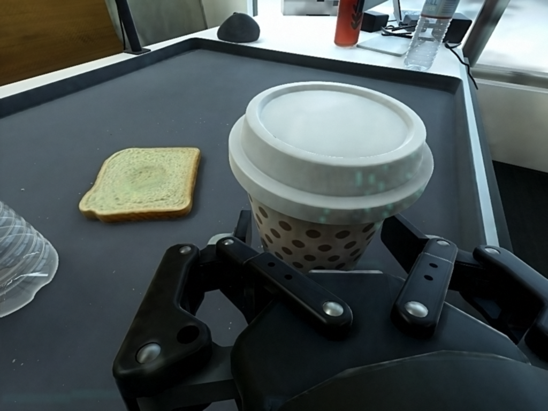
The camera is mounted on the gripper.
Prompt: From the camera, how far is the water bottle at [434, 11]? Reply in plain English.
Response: Around 47.8cm.

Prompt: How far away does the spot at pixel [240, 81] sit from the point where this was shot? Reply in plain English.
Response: 47.7cm.

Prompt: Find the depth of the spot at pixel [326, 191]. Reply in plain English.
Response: 8.3cm from the camera.

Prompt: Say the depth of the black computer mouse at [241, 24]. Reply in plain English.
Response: It's about 67.6cm away.

